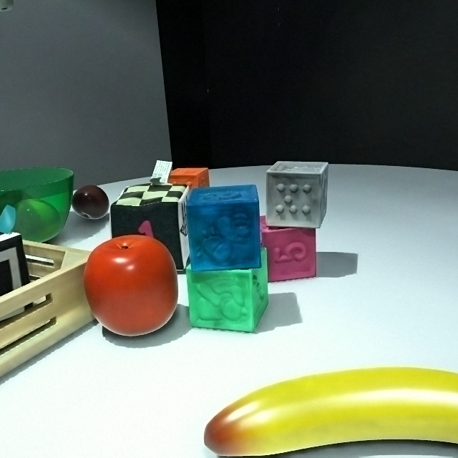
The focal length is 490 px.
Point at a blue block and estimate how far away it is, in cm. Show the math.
Location: (231, 241)
Edges: (187, 230), (260, 226)
Size in pixels = √((260 − 187)² + (230 − 226)²) = 73 px
Actual size ≈ 5.5 cm
Depth = focal length × actual size / size in pixels = 490 × 5.5 / 73 = 36.9 cm
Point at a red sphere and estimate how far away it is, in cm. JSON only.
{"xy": [119, 283], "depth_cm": 35.6}
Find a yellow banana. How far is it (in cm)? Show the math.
Location: (364, 408)
Edges: (385, 366), (385, 439)
Size in pixels = 439 − 366 = 73 px
Actual size ≈ 3.7 cm
Depth = focal length × actual size / size in pixels = 490 × 3.7 / 73 = 24.8 cm
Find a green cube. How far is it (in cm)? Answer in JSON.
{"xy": [224, 300], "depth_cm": 38.6}
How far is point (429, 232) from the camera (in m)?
0.595
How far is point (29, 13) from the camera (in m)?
1.381
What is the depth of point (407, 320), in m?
0.394
